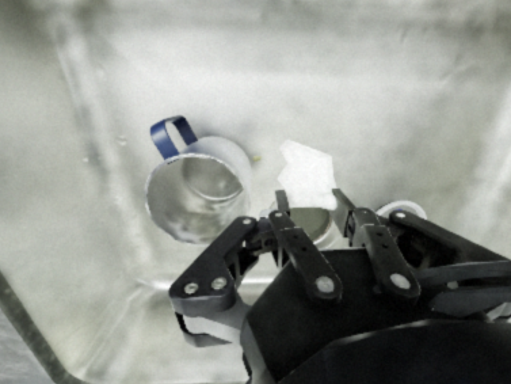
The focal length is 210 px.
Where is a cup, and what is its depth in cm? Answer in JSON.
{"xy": [195, 194], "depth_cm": 27.8}
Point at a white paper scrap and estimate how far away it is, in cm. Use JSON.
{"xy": [301, 177], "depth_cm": 16.7}
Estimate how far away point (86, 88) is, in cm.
22.7
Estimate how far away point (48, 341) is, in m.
0.206
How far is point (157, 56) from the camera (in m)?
0.223
